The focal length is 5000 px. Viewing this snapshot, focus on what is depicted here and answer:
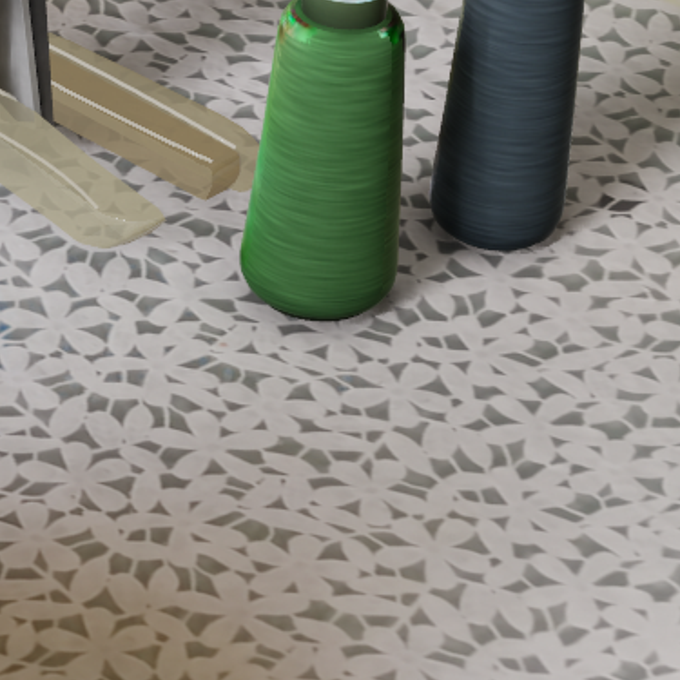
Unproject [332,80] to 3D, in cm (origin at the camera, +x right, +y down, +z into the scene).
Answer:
(-0.2, -7.8, 151.3)

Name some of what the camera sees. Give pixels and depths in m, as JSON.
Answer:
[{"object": "green thread cone", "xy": [329, 242], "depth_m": 1.542}, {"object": "translucent plastic case", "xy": [185, 158], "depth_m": 1.612}]

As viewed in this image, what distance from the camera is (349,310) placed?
1.557m

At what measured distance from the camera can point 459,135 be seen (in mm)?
1589

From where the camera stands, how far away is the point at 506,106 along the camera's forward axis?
1575mm

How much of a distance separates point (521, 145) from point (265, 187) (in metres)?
0.090

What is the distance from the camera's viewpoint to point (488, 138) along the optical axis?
1.582 m

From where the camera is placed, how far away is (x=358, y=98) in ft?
4.978

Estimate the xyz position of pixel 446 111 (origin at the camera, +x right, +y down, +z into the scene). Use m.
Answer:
(0.034, -0.073, 1.594)

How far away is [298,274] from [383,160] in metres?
0.046

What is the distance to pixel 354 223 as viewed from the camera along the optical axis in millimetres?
1540

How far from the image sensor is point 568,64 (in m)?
1.576

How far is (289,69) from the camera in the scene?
4.981ft
